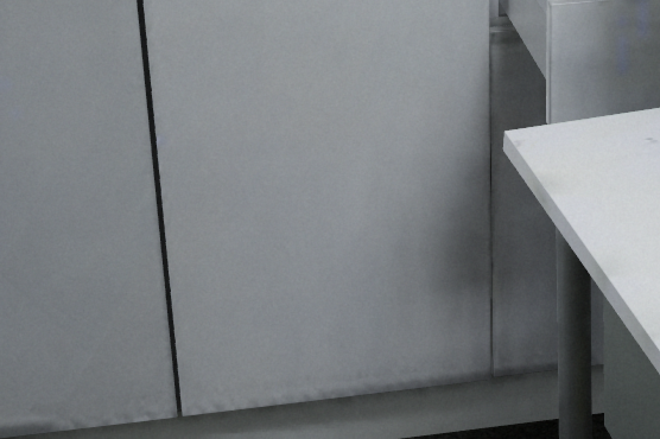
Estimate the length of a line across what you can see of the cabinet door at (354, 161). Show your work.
Physical size ≈ 44.8 cm
Endpoints: (159, 176), (490, 152)
Size in pixels = √((490 − 159)² + (176 − 152)²) = 332 px
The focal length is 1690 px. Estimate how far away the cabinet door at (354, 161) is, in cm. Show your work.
Depth = focal length × physical size ÷ size in pixels = 1690 × 44.8 ÷ 332 = 228.0 cm
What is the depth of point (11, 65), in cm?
213.3
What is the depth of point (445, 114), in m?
2.28
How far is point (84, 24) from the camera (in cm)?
212.9
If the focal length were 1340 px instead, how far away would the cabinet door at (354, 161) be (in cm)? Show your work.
Depth = focal length × physical size ÷ size in pixels = 1340 × 44.8 ÷ 332 = 180.8 cm
